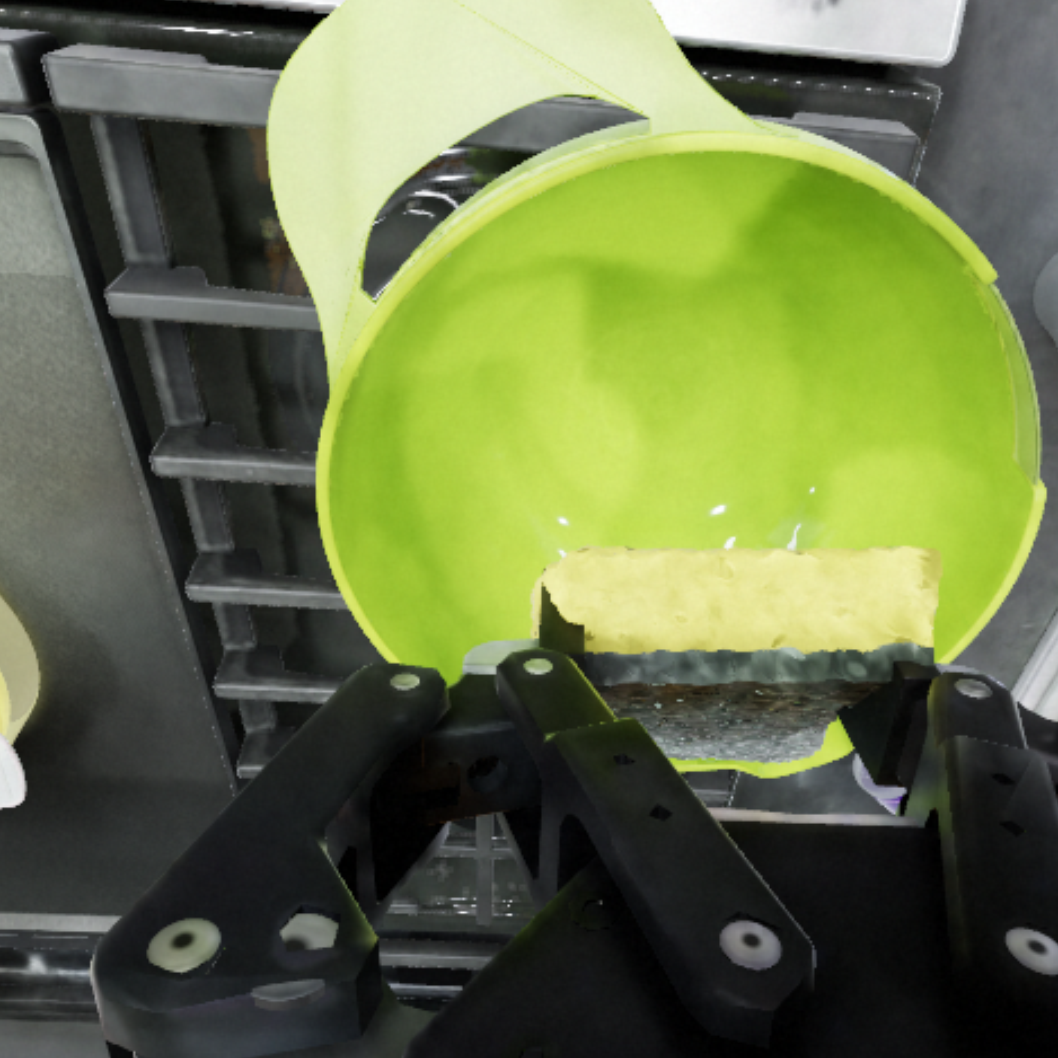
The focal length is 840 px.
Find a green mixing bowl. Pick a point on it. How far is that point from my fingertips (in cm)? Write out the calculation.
Where the fingertips would meet: at (699, 621), depth ~ 17.2 cm
Green mixing bowl: at (713, 373), depth ~ 27.8 cm
Ahead = object depth - fingertip depth = 27.8 - 17.2 = 10.6 cm
Right of the fingertips ~ 2.0 cm
Down from the fingertips ~ -8.1 cm
Straight-line distance = sqrt(ahead**2 + right**2 + down**2) = sqrt(10.6**2 + 2.0**2 + (-8.1)**2) = 13.5 cm
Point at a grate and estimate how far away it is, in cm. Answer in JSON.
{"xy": [201, 452], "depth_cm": 30.8}
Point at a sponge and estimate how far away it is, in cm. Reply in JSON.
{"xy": [713, 626], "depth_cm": 14.0}
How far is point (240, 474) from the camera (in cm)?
30.9
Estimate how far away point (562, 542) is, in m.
0.31
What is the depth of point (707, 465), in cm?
29.9
